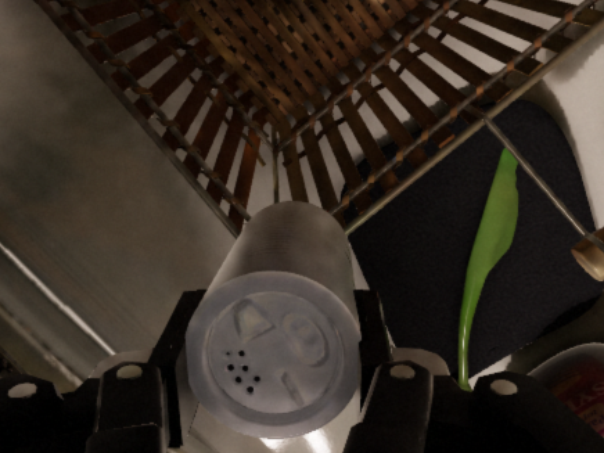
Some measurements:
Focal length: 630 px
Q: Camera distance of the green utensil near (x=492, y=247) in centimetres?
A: 35.9 cm
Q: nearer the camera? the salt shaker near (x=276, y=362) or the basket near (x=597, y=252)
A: the salt shaker
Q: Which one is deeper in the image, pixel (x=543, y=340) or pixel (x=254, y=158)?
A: pixel (x=543, y=340)
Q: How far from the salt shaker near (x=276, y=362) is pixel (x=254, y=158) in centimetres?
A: 19.9 cm
